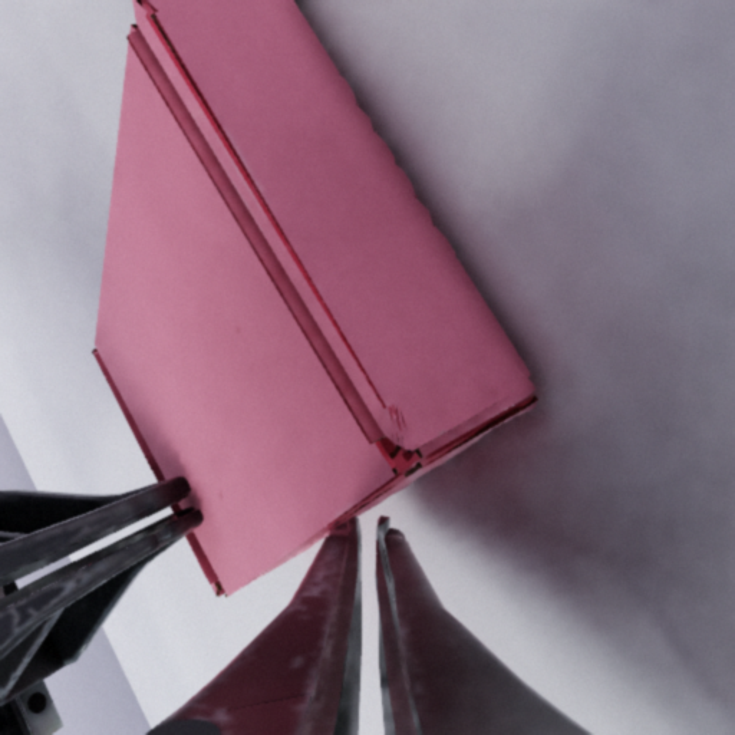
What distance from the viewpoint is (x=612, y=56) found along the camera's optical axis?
0.081 metres

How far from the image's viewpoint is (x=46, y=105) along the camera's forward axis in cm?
25.2

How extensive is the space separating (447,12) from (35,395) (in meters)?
0.490

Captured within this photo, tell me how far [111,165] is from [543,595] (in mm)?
174

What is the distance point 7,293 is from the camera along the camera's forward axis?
454mm

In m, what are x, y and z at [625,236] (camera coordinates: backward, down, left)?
(-0.088, -0.016, -0.031)

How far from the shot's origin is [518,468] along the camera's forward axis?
11.9 cm

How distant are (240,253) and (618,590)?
7.6 cm

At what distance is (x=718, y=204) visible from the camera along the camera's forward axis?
0.253ft

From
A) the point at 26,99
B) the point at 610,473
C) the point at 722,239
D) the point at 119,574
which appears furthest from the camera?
the point at 26,99

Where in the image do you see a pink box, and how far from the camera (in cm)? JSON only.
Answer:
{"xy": [254, 333], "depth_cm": 11.9}

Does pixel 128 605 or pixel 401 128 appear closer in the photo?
pixel 401 128

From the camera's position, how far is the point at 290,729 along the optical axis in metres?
0.067

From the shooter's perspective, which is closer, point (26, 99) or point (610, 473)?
point (610, 473)

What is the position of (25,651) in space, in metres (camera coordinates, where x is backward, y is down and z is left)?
(-0.190, 0.073, 0.088)

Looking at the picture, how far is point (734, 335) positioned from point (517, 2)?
0.046m

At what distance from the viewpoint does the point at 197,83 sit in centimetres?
10.5

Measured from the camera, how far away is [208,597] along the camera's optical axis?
322 mm
